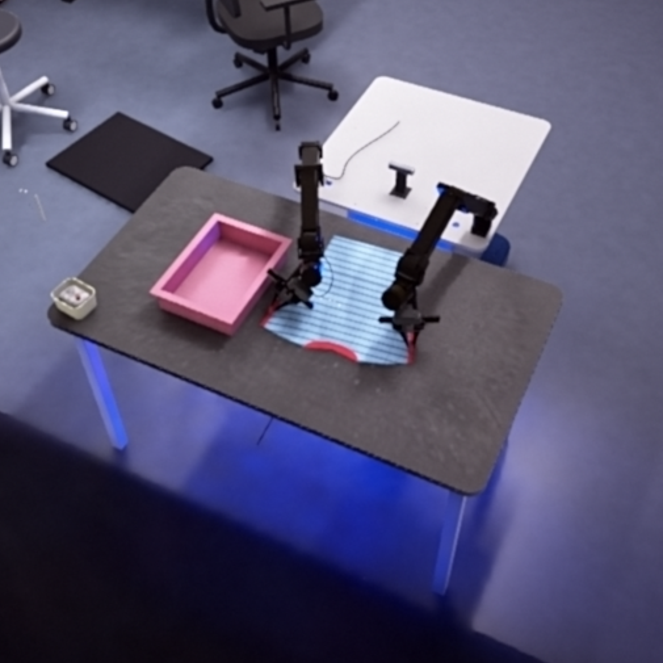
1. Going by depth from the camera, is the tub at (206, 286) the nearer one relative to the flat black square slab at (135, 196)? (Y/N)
Y
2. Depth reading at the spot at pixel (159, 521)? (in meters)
3.00 meters
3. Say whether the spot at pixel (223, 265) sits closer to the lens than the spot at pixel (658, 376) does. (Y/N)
Y
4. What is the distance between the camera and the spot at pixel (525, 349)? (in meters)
2.51 meters
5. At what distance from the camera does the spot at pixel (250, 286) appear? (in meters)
2.67 meters
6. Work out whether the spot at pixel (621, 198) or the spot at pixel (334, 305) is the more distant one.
The spot at pixel (621, 198)
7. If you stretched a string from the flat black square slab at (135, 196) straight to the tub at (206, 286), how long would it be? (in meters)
1.50 meters
